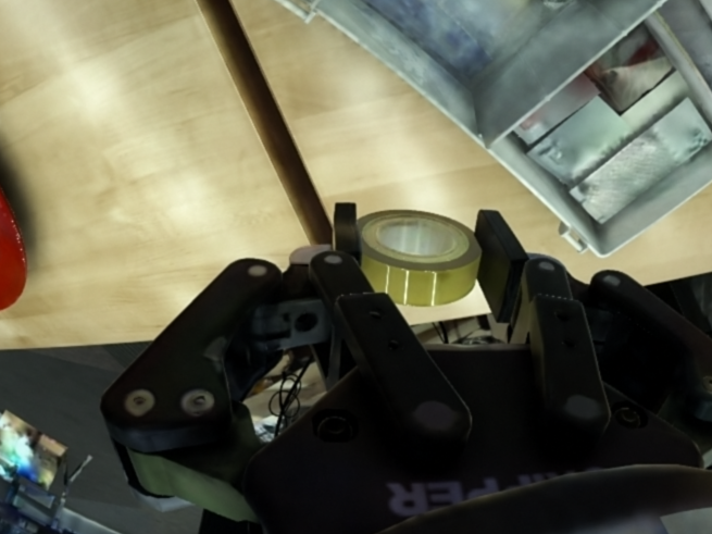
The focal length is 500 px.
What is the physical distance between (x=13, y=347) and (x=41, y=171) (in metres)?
0.29

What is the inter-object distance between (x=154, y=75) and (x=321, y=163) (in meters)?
0.10

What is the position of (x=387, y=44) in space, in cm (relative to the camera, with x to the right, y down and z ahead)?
(1.3, -9.2, 19.4)

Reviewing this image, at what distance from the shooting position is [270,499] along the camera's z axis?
0.07 meters

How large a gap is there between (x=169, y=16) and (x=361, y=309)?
19.5 cm

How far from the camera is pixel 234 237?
31.6 cm

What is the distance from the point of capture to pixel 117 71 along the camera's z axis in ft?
0.77

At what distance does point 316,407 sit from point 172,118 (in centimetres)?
22.0

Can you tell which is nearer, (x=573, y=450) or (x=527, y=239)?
(x=573, y=450)

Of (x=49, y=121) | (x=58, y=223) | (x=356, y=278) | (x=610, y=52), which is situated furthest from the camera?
(x=58, y=223)

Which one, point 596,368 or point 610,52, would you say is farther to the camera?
point 610,52

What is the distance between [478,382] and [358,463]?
31mm

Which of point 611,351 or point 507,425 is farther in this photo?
point 611,351

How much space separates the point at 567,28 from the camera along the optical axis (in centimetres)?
18.5

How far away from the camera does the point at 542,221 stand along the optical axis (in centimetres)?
28.8

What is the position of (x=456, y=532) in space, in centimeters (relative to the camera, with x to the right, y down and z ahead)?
(0.9, 2.4, 4.1)

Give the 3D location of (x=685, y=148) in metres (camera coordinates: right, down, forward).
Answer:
(0.171, -0.059, 0.218)

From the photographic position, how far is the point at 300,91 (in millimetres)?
240

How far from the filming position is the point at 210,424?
77 millimetres

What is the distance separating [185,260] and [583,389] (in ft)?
0.99

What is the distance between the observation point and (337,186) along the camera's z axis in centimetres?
28.2

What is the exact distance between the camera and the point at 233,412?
87 millimetres

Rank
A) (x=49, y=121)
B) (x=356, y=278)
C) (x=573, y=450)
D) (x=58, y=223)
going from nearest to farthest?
(x=573, y=450)
(x=356, y=278)
(x=49, y=121)
(x=58, y=223)
